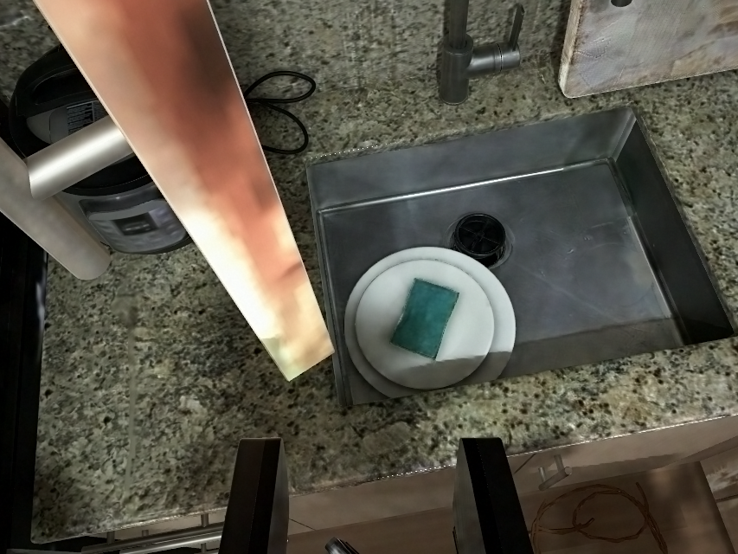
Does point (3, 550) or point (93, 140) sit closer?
point (93, 140)

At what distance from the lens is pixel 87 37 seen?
75 millimetres

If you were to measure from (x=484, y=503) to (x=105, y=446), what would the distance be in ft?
2.62

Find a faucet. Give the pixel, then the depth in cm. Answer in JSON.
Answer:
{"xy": [457, 91], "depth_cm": 96.5}

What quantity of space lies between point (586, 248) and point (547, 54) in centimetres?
32.4

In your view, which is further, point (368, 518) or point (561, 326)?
point (368, 518)

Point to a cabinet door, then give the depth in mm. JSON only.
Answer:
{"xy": [170, 120], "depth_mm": 92}

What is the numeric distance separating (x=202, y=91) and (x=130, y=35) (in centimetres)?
1.5

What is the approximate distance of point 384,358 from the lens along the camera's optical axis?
37.67 inches

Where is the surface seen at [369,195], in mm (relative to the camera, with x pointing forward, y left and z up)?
(1091, 0, 143)

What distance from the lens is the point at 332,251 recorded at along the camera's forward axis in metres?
1.07

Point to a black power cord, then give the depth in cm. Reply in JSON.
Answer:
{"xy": [267, 101], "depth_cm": 100.4}

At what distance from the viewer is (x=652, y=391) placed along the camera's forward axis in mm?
784

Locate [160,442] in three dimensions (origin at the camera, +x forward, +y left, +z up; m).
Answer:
(0.793, 0.266, -0.211)

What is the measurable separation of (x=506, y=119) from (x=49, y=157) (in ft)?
2.99

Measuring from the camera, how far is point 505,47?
929 mm

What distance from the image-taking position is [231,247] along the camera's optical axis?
0.13 m

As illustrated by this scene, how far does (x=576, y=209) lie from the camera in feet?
3.53

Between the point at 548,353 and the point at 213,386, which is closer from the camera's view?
the point at 213,386

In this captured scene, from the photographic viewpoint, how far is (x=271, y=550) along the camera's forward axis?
9.8 centimetres
